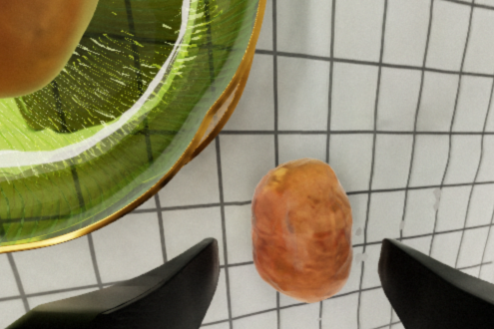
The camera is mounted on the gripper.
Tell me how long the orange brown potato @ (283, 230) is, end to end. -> 8.0 centimetres
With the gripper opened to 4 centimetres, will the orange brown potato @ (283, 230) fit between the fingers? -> No
